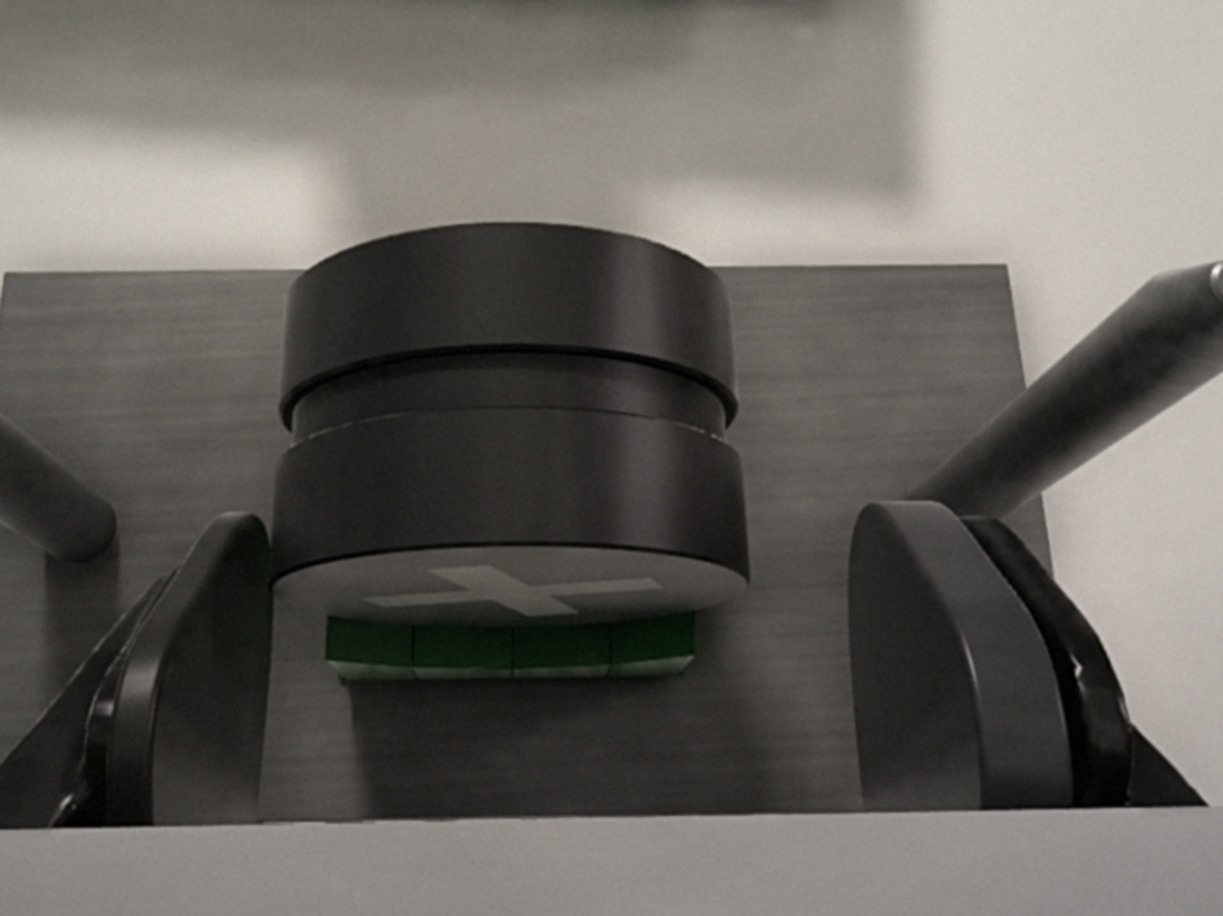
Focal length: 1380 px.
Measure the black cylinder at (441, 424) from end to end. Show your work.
Real size ≈ 4.4 cm
Edges: (283, 424), (731, 424)
Apparent size = 731 - 283 = 448 px
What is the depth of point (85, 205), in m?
0.199
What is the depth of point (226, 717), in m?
0.128
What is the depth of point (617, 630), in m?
0.157
